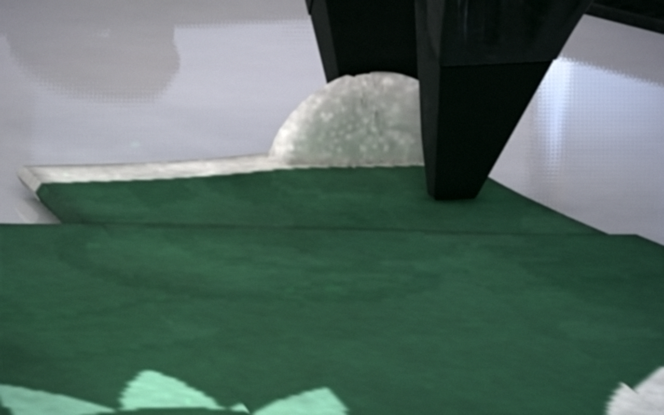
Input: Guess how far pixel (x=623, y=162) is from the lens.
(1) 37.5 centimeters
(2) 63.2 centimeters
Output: 2
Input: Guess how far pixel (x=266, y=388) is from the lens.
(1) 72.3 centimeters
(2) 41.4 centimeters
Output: 2
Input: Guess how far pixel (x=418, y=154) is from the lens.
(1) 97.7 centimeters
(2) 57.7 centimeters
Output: 2
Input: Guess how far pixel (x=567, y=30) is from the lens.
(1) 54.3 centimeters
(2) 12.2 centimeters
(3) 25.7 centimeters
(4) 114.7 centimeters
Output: 1
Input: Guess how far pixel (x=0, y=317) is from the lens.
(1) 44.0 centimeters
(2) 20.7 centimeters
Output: 1
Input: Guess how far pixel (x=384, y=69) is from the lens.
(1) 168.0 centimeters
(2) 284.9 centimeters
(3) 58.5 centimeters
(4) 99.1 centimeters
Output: 3
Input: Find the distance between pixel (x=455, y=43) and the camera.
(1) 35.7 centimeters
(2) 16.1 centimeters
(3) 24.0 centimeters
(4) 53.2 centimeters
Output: 4
